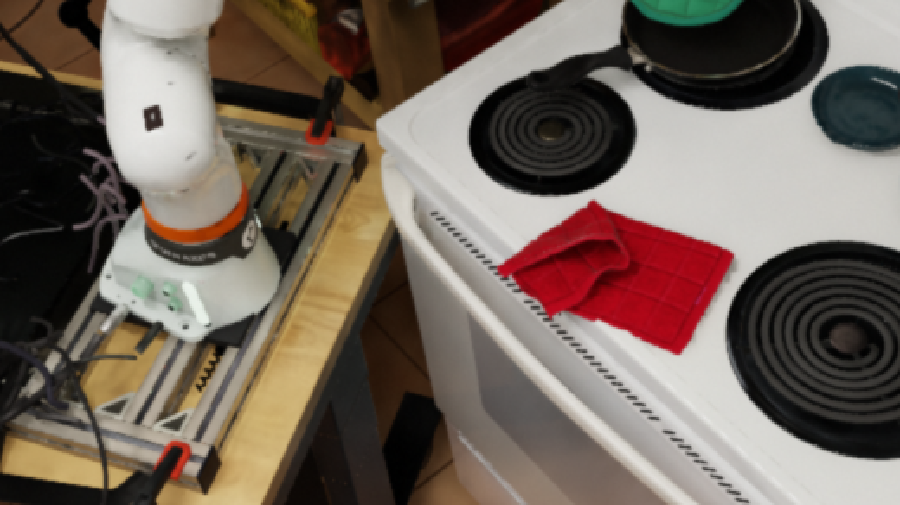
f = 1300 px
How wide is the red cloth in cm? 19
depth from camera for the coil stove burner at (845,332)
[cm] 127
